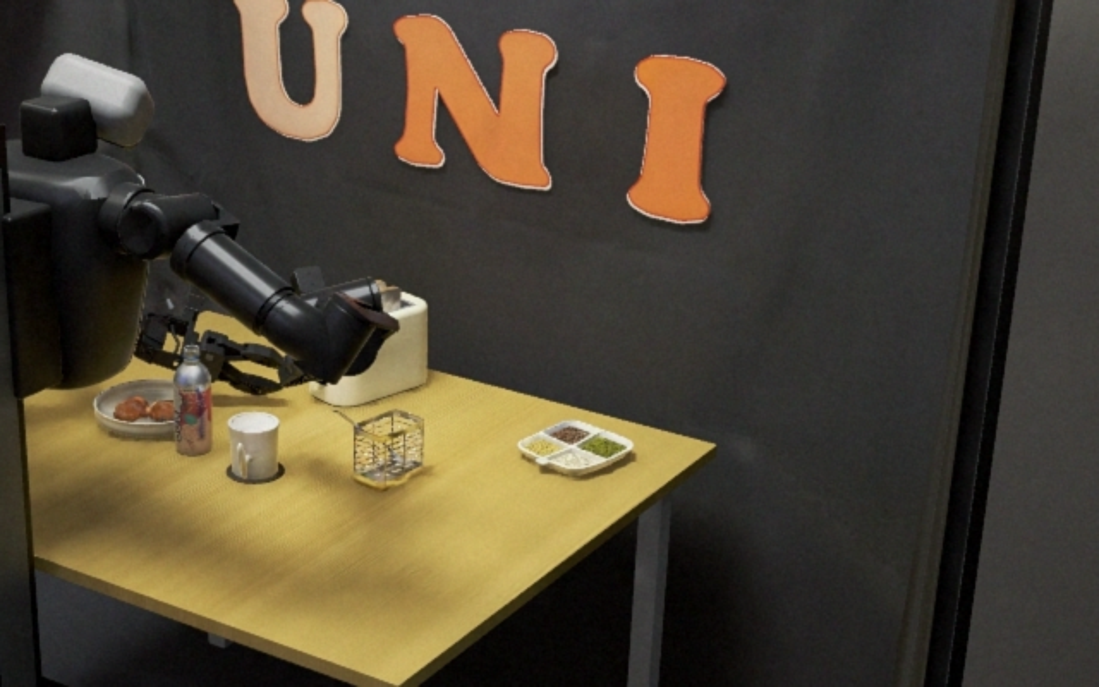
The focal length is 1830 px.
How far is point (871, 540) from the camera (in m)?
3.336
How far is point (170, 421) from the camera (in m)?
3.238
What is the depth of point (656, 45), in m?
3.247
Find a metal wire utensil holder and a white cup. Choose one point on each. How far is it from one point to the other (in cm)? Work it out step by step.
Metal wire utensil holder: pixel (371, 474), depth ≈ 314.3 cm
White cup: pixel (258, 459), depth ≈ 309.4 cm
Gap across the image ≈ 19.0 cm
Depth gap = 314.3 - 309.4 = 4.9 cm
Total distance = √(gap across the image² + depth gap²) = √(19.0² + 4.9²) = 19.6 cm
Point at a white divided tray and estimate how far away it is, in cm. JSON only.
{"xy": [550, 449], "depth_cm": 323.5}
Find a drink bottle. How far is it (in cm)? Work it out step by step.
Position in the image: (191, 376)
Opposite edges: (193, 345), (193, 456)
Size in the image = 456 - 345 = 111 px
Physical size ≈ 19.5 cm
Depth = focal length · physical size / size in the image = 1830 · 19.5 / 111 = 321.5 cm
